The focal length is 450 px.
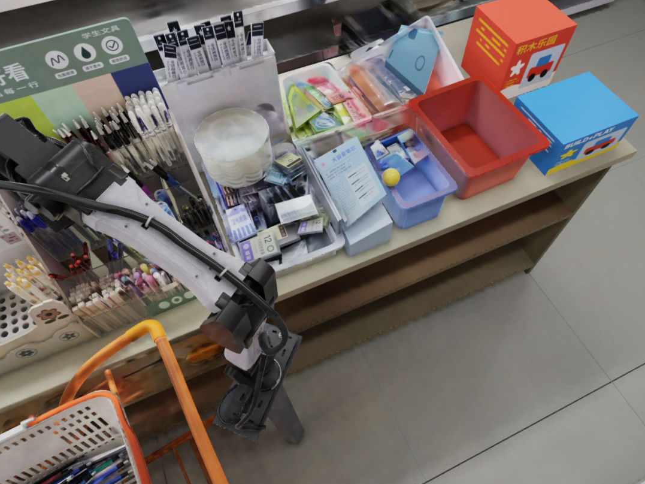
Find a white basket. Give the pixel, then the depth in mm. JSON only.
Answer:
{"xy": [51, 444], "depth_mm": 939}

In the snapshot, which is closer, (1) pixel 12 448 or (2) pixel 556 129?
(1) pixel 12 448

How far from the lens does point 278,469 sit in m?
1.55

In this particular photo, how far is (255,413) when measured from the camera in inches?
34.87

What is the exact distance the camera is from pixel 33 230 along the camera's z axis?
0.84 m

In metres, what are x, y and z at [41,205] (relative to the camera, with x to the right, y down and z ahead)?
(-0.289, -0.037, 0.473)

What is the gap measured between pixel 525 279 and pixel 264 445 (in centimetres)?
123.7

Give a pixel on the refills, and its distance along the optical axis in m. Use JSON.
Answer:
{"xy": [179, 58], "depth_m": 0.958}

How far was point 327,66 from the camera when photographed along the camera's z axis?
1.25m

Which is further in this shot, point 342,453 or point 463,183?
point 342,453

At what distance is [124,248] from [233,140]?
375 mm

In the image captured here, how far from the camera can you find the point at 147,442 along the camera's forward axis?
5.303 feet

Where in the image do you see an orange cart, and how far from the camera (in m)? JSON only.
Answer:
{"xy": [212, 471], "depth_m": 0.762}

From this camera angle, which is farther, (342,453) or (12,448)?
(342,453)

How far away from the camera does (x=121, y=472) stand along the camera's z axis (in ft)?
3.37

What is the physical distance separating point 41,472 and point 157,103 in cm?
82.3

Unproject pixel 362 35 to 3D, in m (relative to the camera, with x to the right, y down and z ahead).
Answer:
(0.209, -1.082, 2.327)

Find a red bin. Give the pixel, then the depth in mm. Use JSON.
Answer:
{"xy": [450, 121], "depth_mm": 1253}

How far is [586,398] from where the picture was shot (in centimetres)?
161.6

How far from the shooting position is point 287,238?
1.02 meters

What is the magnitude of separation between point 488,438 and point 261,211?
1158mm
